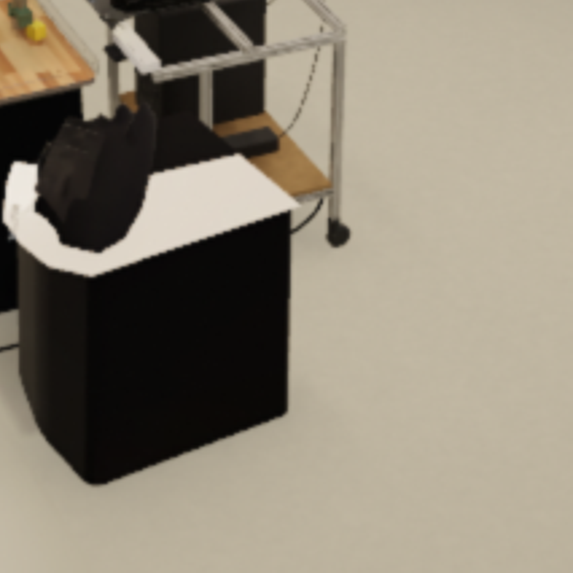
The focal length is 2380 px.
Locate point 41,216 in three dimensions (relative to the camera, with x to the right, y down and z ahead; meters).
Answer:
(-0.450, -0.128, 4.363)

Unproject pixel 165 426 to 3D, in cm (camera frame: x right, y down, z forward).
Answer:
(-23.0, 26.5, 451.4)

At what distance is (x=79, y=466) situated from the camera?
4.505m

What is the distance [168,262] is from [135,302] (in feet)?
0.308

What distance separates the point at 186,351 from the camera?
4.447 meters

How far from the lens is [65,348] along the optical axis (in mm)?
4410

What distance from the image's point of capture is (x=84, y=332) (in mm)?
4321

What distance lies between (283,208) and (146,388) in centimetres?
42.3

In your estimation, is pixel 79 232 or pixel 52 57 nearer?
pixel 79 232

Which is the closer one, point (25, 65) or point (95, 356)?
point (95, 356)

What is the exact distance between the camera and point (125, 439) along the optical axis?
4.472m

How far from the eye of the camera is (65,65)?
4731 millimetres

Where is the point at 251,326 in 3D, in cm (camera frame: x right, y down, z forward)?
(-6.6, 7.6, 451.0)

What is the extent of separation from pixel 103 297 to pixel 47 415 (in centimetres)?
40.5

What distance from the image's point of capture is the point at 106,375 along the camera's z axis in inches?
171.75

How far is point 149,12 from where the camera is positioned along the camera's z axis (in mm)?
4874

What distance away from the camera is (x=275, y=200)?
4419 millimetres

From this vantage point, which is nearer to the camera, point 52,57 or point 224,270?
point 224,270

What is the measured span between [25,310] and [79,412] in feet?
0.927

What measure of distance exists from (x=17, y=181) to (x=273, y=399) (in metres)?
0.661

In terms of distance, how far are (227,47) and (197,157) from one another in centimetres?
67.3
